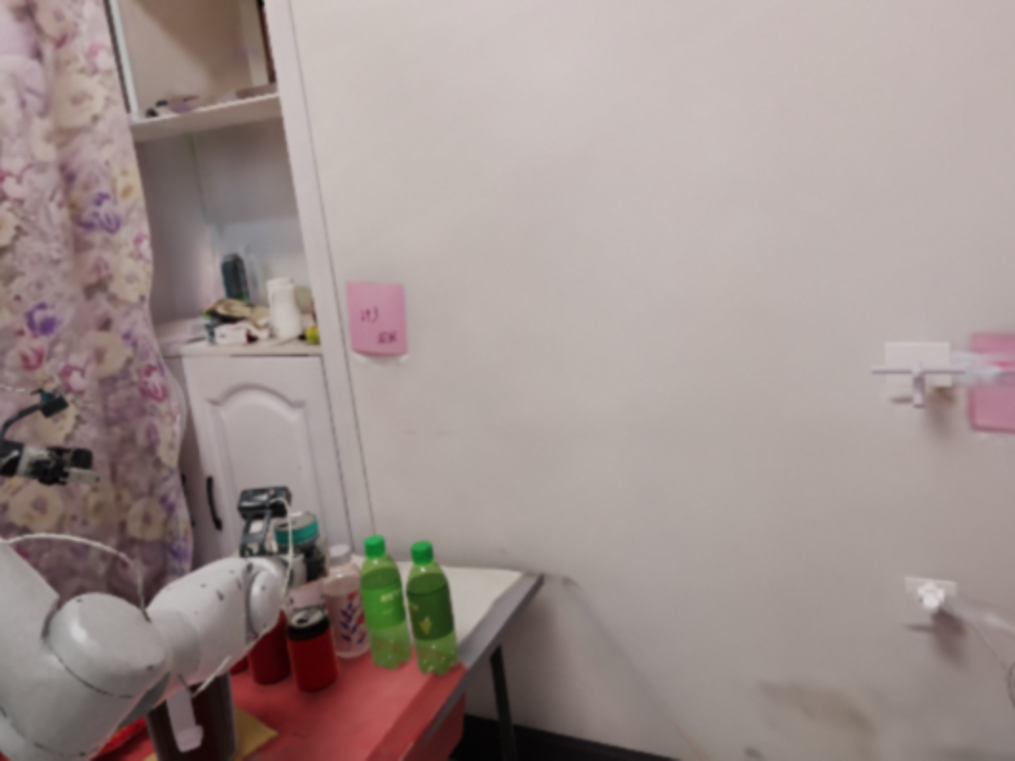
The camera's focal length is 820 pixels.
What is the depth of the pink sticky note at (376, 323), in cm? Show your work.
Actual size ≈ 14.9 cm
Opposite edges: (374, 284), (379, 358)
Apparent size = √((379 − 374)² + (358 − 284)²) = 74 px
Depth = focal length × actual size / apparent size = 820 × 14.9 / 74 = 165.1 cm
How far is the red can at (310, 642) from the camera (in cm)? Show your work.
Actual size ≈ 12.3 cm
Opposite edges: (305, 608), (319, 691)
Apparent size = √((319 − 305)² + (691 − 608)²) = 84 px
Depth = focal length × actual size / apparent size = 820 × 12.3 / 84 = 120.1 cm
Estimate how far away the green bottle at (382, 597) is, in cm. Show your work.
Actual size ≈ 18.1 cm
Opposite edges: (376, 556), (394, 668)
Apparent size = √((394 − 376)² + (668 − 556)²) = 113 px
Depth = focal length × actual size / apparent size = 820 × 18.1 / 113 = 131.3 cm
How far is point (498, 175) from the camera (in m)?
1.460
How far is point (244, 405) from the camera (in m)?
1.839
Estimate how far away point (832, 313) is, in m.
1.260
